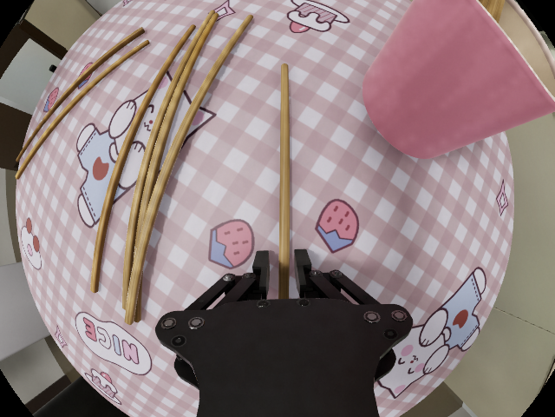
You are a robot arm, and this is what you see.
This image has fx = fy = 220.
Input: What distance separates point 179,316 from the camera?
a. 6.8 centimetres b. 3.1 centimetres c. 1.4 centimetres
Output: a.
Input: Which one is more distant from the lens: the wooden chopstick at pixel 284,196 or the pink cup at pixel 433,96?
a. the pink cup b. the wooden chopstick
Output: b.
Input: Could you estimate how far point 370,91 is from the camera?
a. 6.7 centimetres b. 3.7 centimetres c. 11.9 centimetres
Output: c.
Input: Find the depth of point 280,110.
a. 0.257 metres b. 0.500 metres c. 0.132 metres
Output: c.
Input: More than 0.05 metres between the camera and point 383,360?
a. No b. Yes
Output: b.
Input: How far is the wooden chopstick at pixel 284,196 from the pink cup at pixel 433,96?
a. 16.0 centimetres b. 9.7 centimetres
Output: b.
